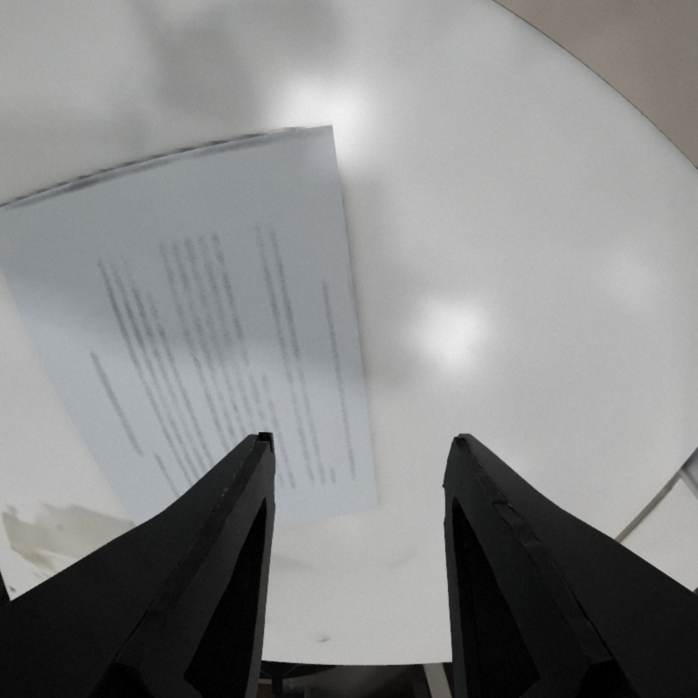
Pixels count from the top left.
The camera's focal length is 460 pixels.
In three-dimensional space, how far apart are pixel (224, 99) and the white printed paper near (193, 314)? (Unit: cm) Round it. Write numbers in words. Nine centimetres.
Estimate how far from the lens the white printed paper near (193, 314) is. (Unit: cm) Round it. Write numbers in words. Eighteen centimetres.
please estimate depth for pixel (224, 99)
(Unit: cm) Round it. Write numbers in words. Fourteen centimetres.
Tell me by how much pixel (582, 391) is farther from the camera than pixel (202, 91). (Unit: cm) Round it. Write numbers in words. Ten centimetres.
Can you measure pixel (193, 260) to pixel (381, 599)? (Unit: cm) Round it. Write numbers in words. Thirty centimetres.
